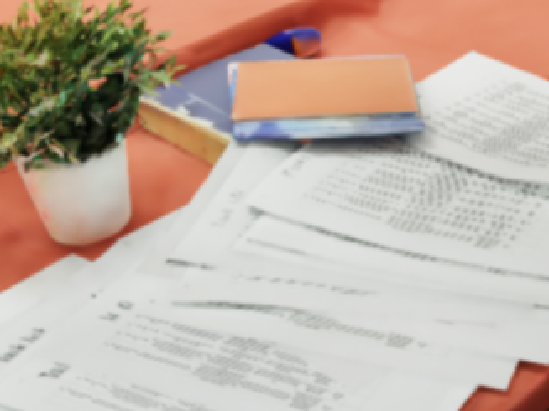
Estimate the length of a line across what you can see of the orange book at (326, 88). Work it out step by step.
True size ~ 19.0 cm
Opposite edges: (235, 92), (411, 85)
Size in the image = sqrt((411 - 235)**2 + (92 - 85)**2) = 176 px
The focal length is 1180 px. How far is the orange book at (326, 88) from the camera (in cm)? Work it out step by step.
Depth = focal length * true size / size in the image = 1180 * 19.0 / 176 = 127.4 cm
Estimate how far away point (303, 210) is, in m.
1.10
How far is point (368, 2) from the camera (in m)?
1.56
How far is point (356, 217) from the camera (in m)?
1.09
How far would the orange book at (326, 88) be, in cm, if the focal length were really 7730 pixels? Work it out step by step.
Depth = focal length * true size / size in the image = 7730 * 19.0 / 176 = 834.5 cm
